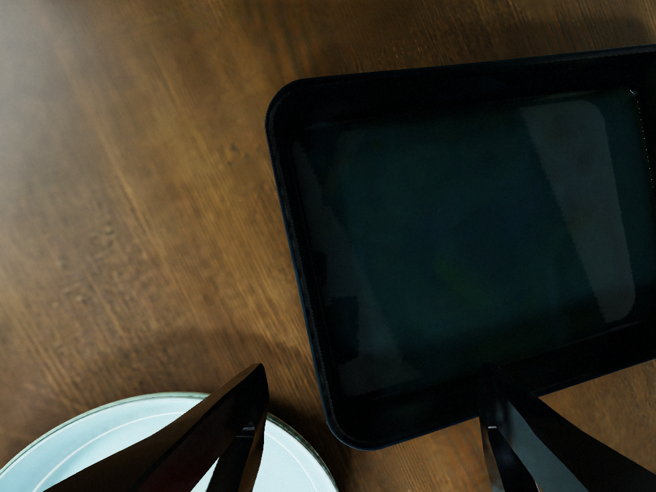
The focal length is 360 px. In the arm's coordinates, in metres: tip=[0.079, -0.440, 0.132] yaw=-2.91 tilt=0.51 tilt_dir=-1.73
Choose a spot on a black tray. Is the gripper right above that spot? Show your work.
Black tray: at (437, 211)
Going straight down, the gripper lands at: (334, 324)
Gap right in the picture ~ 0.063 m
Gap up in the picture ~ 0.068 m
Picture right, in the arm's axes = (cos(yaw), sin(yaw)) = (cos(-2.91), sin(-2.91)) = (-0.973, -0.230)
Picture up, in the arm's axes = (-sin(yaw), cos(yaw)) = (0.230, -0.973)
Move = gap right * picture right + gap up * picture up = 0.063 * (-0.973, -0.230) + 0.068 * (0.230, -0.973) = (-0.046, -0.081) m
Target = tip + move = (0.079, -0.440) + (-0.046, -0.081) = (0.033, -0.521) m
Length of the move = sqrt((-0.046)**2 + (-0.081)**2) = 0.093 m
Lined up (within 0.02 m)? 0.093 >= 0.02, so no
